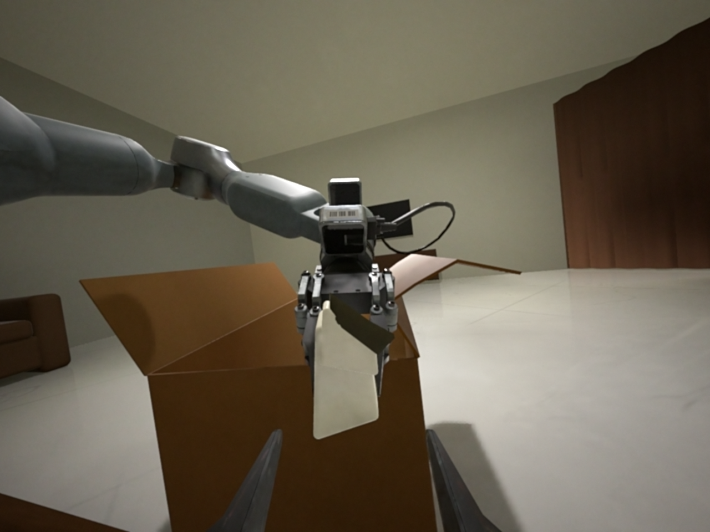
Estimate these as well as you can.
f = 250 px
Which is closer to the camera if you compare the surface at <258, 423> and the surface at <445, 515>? The surface at <445, 515>
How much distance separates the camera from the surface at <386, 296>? 210 mm
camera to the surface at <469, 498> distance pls 74 mm
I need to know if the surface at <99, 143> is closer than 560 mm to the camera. Yes
